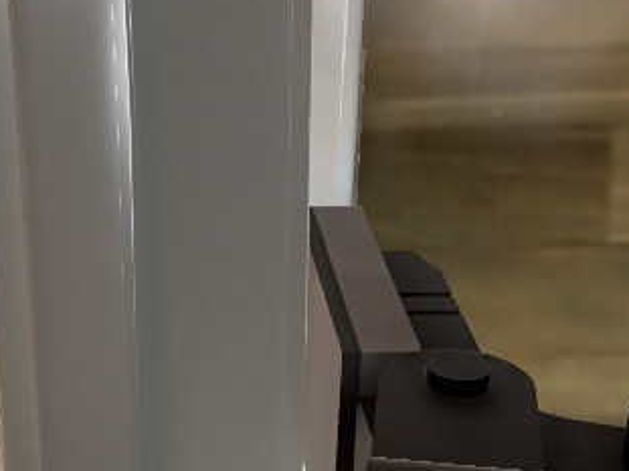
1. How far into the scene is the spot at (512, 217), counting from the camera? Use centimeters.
48.0 centimeters
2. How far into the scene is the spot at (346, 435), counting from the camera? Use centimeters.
12.6 centimeters
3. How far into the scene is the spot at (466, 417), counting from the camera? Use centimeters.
11.2 centimeters
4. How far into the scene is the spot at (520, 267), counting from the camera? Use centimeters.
48.7 centimeters
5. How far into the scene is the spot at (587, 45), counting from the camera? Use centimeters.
45.9 centimeters
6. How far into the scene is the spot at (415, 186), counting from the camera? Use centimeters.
47.6 centimeters
